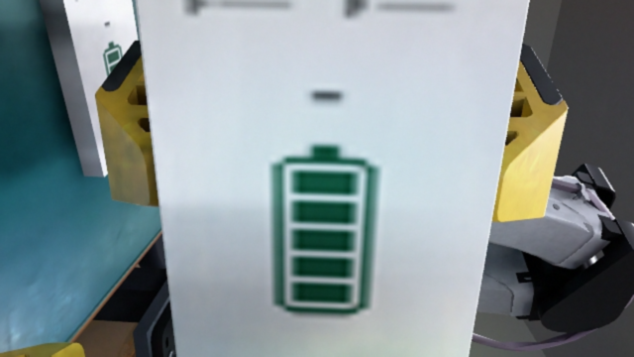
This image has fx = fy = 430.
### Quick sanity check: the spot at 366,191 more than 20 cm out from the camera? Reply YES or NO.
NO

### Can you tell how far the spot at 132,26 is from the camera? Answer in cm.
29.1 cm.

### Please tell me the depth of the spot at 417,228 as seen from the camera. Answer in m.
Its depth is about 0.100 m.

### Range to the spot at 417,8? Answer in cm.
Roughly 8.4 cm.

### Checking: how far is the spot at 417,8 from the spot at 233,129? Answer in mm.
Approximately 45 mm.

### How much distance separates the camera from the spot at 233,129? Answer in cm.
About 9.4 cm from the camera.

